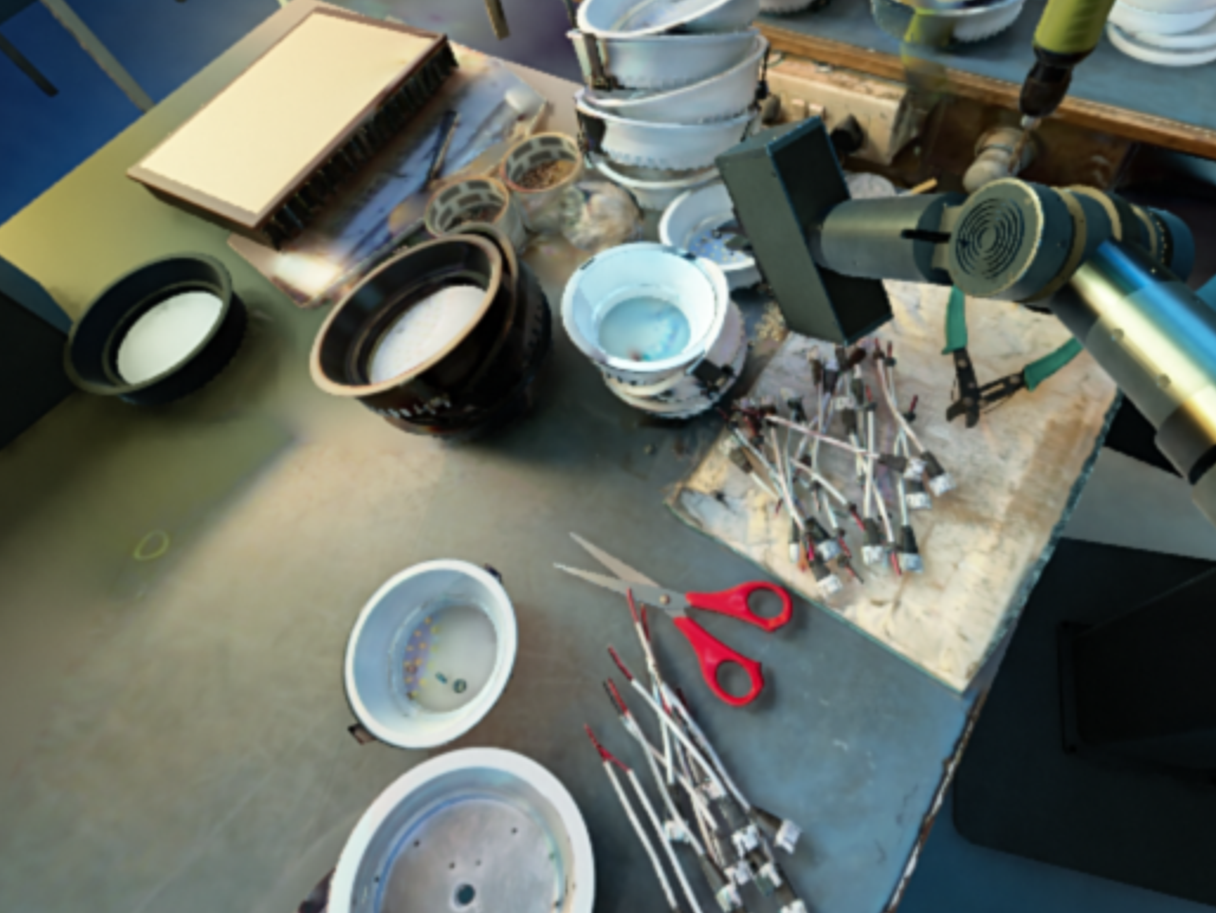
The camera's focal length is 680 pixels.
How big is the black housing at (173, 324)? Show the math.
Real size ≈ 17.2 cm
Edges: (68, 377), (236, 293)
Apparent size = √((236 − 68)² + (377 − 293)²) = 188 px
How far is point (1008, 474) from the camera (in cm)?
50.8
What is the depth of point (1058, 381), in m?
0.54
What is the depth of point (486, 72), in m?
0.86
